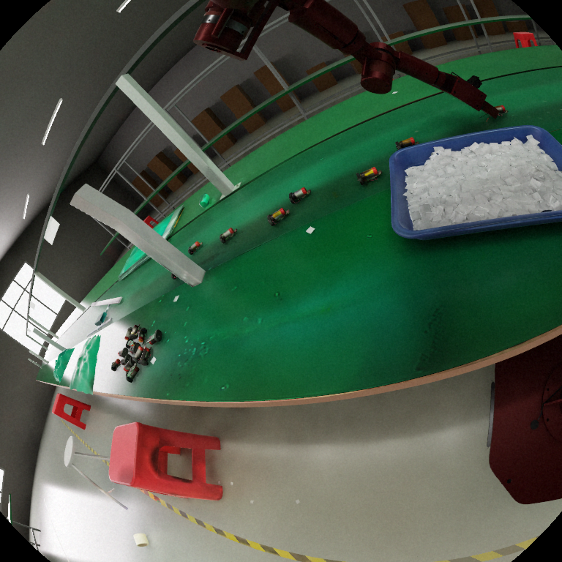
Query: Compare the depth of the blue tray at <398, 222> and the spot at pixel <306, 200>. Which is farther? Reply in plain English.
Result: Looks like the spot at pixel <306, 200>.
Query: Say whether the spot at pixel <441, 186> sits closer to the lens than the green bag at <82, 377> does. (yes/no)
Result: Yes.
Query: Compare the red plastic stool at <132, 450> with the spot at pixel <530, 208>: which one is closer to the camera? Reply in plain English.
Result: Closer: the spot at pixel <530, 208>
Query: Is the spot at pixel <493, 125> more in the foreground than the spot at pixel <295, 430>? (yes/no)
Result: Yes.
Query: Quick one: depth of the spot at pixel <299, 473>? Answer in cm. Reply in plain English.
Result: That's 85.5 centimeters.
